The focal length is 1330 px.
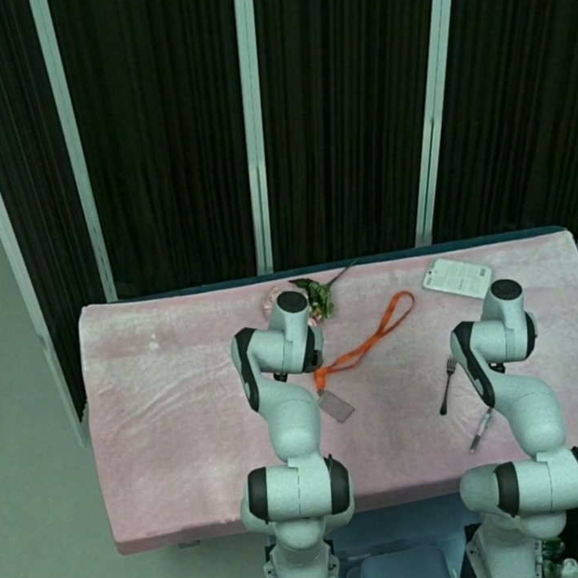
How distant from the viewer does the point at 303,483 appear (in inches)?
102.97

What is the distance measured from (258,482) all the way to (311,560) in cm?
55.9

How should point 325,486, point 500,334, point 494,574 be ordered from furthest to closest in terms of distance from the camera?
point 494,574, point 500,334, point 325,486

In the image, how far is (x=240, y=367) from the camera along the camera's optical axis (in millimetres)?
2872

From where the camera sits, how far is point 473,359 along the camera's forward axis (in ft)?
9.33

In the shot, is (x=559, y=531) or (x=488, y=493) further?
(x=488, y=493)

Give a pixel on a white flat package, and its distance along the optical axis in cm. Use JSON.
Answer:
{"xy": [440, 271], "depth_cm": 373.4}

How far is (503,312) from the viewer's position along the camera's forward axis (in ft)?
9.56

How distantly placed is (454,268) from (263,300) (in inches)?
21.49

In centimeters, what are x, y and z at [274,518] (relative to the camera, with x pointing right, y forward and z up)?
(-3.0, 264.7, -46.0)

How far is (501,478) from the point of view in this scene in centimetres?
263.0

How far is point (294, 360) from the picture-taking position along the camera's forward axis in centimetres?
291.1

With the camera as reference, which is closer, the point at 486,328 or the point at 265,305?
the point at 486,328

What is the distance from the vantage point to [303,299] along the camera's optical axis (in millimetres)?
2944

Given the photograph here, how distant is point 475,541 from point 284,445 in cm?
82.7

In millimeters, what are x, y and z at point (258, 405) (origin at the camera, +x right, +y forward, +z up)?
(-63, 2766, -243)

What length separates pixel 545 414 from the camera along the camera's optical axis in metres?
2.65

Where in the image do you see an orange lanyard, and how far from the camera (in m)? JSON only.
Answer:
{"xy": [325, 400], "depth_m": 3.525}

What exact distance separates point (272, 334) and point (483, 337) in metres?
0.46
